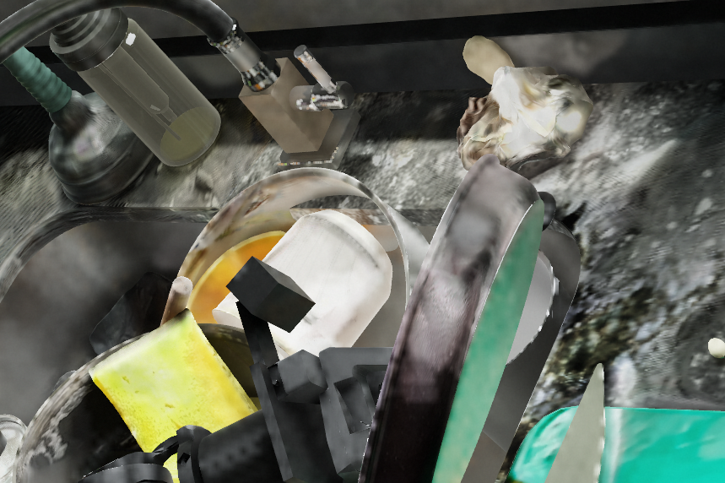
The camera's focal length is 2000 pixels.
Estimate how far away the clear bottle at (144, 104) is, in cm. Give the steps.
Real size ≈ 5.7 cm
Endpoints: (125, 123), (180, 71)
Apparent size = √((180 - 125)² + (123 - 71)²) = 76 px
Depth = focal length × real size / apparent size = 2000 × 5.7 / 76 = 150.0 cm
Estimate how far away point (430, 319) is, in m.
0.848
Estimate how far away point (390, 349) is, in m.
1.027
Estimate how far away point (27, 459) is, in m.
1.312
